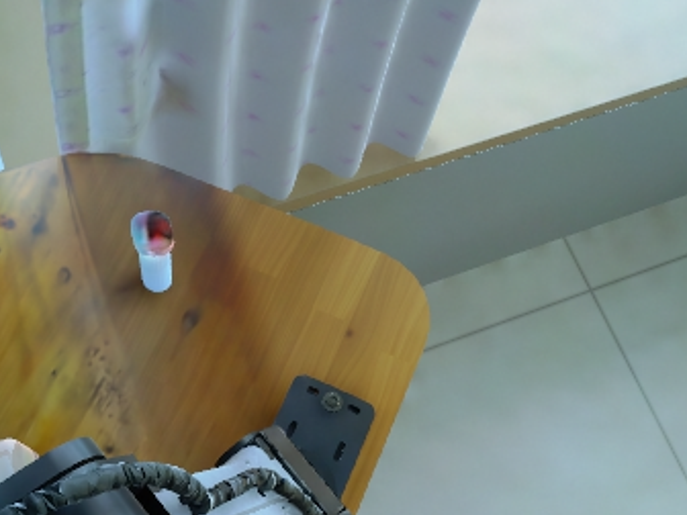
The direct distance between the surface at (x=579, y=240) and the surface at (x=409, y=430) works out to 0.44 m.
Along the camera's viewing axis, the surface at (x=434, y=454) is 1.64 m out.
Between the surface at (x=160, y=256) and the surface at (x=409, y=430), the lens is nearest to the surface at (x=160, y=256).
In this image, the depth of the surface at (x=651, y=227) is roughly 1.83 m.
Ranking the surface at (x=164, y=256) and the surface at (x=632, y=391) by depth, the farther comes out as the surface at (x=632, y=391).
